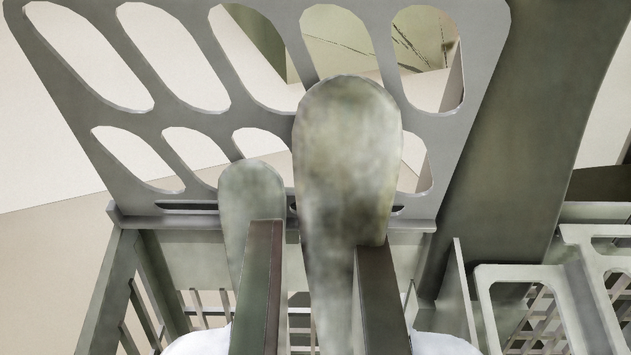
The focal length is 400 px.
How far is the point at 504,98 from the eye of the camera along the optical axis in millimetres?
95

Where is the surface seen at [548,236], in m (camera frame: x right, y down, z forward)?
(0.067, 0.017, 0.113)

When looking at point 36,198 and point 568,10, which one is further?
point 36,198

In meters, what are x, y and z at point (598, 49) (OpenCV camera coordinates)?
(0.064, -0.029, 0.089)

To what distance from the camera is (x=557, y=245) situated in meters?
0.13

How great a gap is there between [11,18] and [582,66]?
4.59 inches

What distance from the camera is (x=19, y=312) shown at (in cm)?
107.2

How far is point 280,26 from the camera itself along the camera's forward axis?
6.9 centimetres

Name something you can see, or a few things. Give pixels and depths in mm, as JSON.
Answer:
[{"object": "spoon", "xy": [368, 127], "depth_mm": 65}]

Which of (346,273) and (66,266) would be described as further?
(66,266)

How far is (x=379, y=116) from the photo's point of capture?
0.06 metres

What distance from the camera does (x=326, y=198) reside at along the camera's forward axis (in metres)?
0.07

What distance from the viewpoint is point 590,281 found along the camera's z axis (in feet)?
0.34

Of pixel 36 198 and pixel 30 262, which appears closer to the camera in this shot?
pixel 30 262

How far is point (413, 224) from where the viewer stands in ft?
0.36

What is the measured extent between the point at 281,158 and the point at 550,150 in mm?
1552

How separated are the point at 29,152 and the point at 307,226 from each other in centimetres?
199.5

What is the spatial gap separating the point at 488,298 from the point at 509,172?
36 mm
